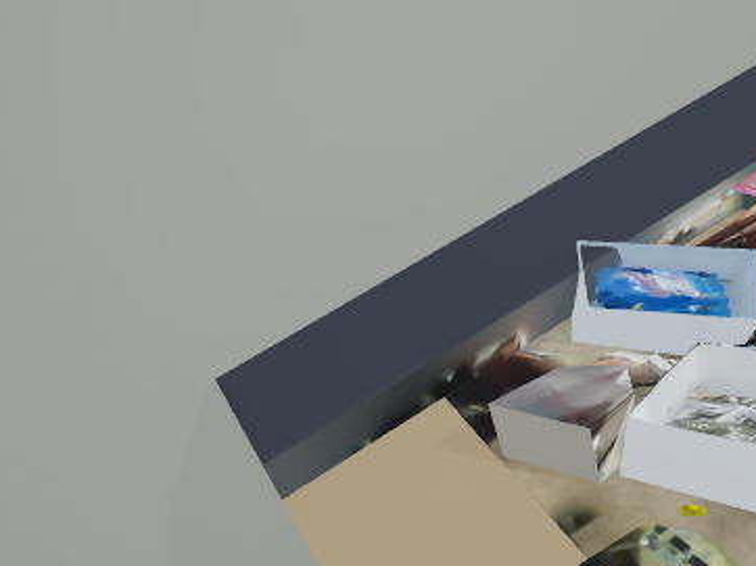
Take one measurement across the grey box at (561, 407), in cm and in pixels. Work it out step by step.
True size ≈ 10.0 cm
Edges: (559, 367), (565, 473)
Apparent size = sqrt((565 - 559)^2 + (473 - 367)^2) = 106 px
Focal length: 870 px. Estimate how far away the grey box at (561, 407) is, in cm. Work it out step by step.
Distance from the camera = focal length * true size / apparent size = 870 * 10.0 / 106 = 82.1 cm
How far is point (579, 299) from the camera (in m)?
0.949
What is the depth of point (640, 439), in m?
0.782
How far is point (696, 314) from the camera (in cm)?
88.8
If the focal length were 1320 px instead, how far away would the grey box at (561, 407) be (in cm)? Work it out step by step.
Distance from the camera = focal length * true size / apparent size = 1320 * 10.0 / 106 = 124.5 cm
